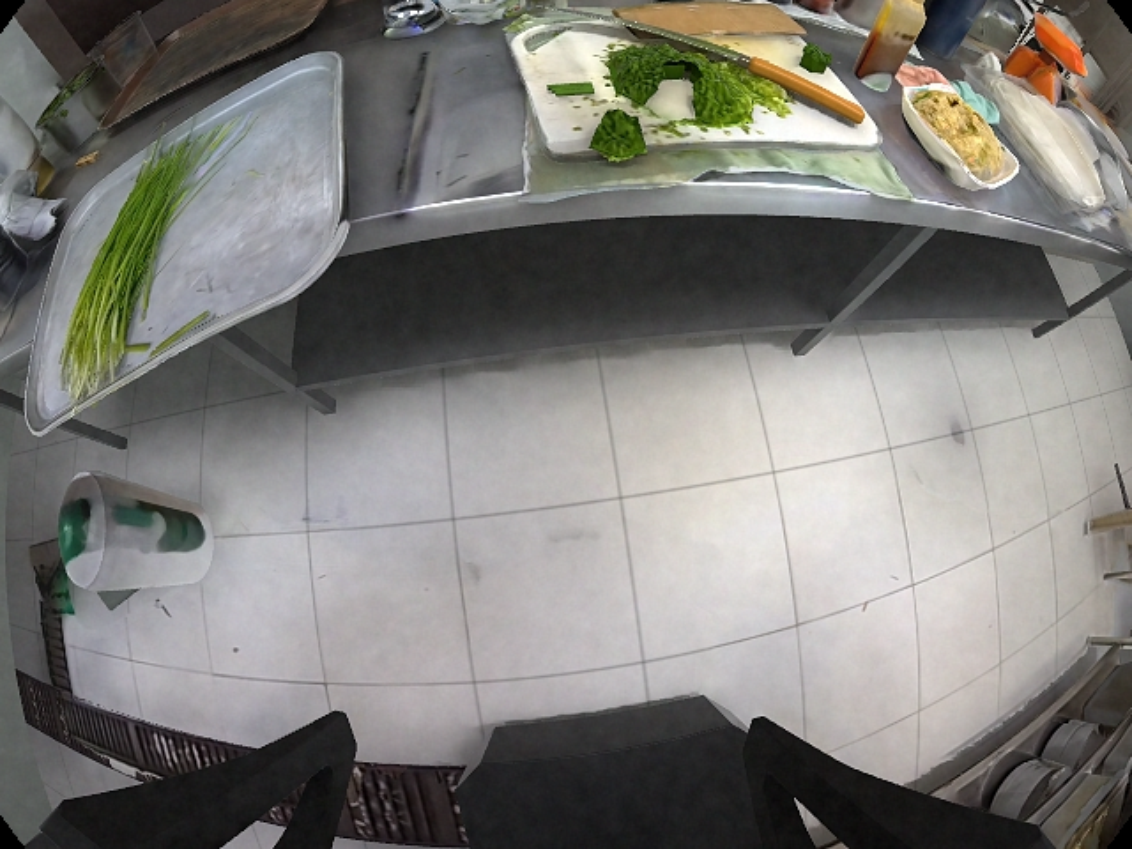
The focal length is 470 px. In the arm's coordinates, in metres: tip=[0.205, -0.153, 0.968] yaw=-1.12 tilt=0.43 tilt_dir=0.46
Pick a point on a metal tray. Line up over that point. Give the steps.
Metal tray: pixel (269, 246)
Going straight down, the gripper lands at: (564, 568)
Error right in the image: about -0.243 m
Error up in the image: about 0.276 m
Image right, in the arm's axes = (cos(yaw), sin(yaw)) = (cos(-1.12), sin(-1.12)) = (0.436, -0.900)
Image up, in the arm's axes = (-sin(yaw), cos(yaw)) = (0.900, 0.436)
Move = error right * image right + error up * image up = -0.243 * (0.436, -0.900) + 0.276 * (0.900, 0.436) = (0.142, 0.339) m
New position = tip + move = (0.205, -0.153) + (0.142, 0.339) = (0.347, 0.186) m
Length of the move = sqrt(0.142^2 + 0.339^2) = 0.368 m
Lined up before the move (within 0.02 m)? 0.368 >= 0.02, so no
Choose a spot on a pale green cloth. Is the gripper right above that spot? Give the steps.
Pale green cloth: pixel (658, 168)
Going straight down, the gripper lands at: (564, 568)
Error right in the image: about 0.078 m
Error up in the image: about 0.333 m
Image right, in the arm's axes = (cos(yaw), sin(yaw)) = (cos(-1.12), sin(-1.12)) = (0.436, -0.900)
Image up, in the arm's axes = (-sin(yaw), cos(yaw)) = (0.900, 0.436)
Move = error right * image right + error up * image up = 0.078 * (0.436, -0.900) + 0.333 * (0.900, 0.436) = (0.334, 0.075) m
New position = tip + move = (0.205, -0.153) + (0.334, 0.075) = (0.539, -0.078) m
Length of the move = sqrt(0.334^2 + 0.075^2) = 0.342 m
Lined up (within 0.02 m)? 0.342 >= 0.02, so no
